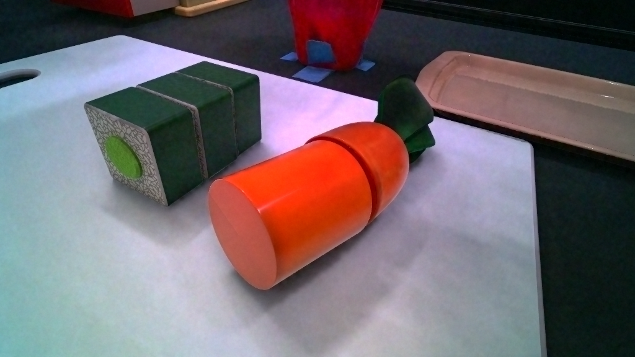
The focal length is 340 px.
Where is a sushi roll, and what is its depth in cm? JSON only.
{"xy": [157, 160], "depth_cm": 12.6}
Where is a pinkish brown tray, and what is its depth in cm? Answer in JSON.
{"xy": [595, 110], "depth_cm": 26.1}
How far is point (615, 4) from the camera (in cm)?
42.8
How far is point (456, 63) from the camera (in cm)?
31.8
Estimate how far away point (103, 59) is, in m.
0.266
